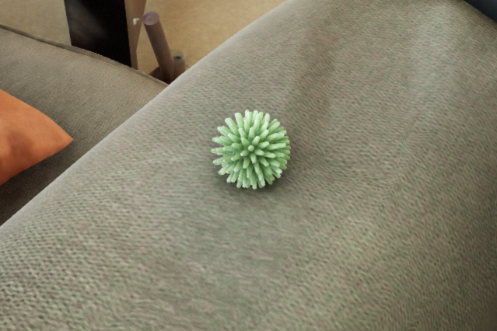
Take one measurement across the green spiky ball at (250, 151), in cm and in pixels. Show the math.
Real size ≈ 4.0 cm
Edge pixels: (247, 187), (254, 110)
Size in the image = √((254 - 247)² + (187 - 110)²) = 77 px
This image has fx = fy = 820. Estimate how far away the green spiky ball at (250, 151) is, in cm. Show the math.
Depth = focal length · real size / size in the image = 820 · 4.0 / 77 = 42.6 cm
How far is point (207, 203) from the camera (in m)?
0.413
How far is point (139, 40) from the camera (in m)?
1.599
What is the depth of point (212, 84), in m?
0.496
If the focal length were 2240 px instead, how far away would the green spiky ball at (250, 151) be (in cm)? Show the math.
Depth = focal length · real size / size in the image = 2240 · 4.0 / 77 = 116.4 cm
